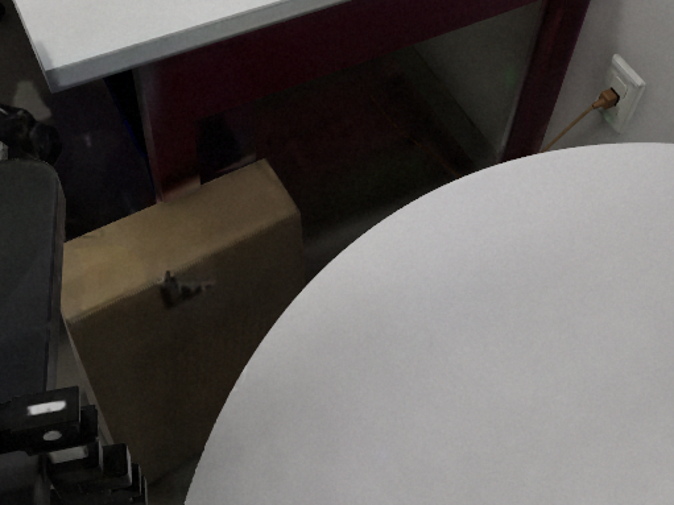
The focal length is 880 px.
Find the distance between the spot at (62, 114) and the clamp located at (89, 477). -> 5.0 ft
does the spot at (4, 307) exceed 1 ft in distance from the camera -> yes
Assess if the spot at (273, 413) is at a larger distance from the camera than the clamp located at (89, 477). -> yes
